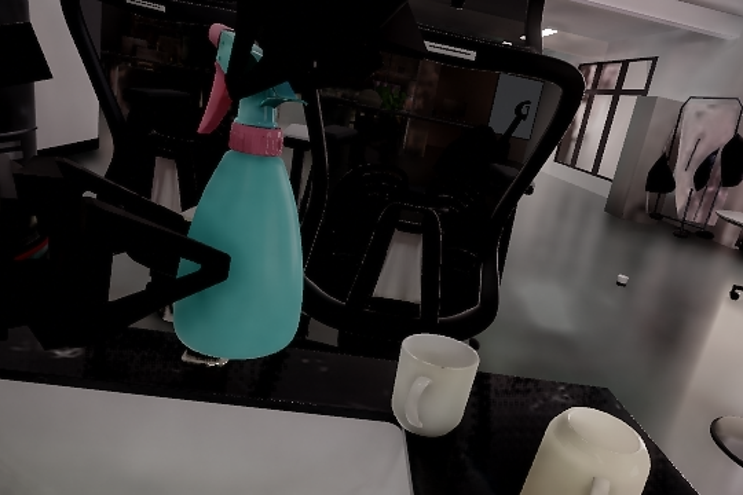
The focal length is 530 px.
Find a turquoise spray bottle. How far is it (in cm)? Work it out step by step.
Position in the image: (263, 266)
Edges: (229, 358), (260, 155)
Size in the image = sqrt((260 - 229)^2 + (358 - 155)^2) = 205 px
Real size ≈ 12.6 cm
Depth = focal length * real size / size in the image = 530 * 12.6 / 205 = 32.6 cm
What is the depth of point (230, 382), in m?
0.544
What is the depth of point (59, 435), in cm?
51.4
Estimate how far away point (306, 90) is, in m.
0.318
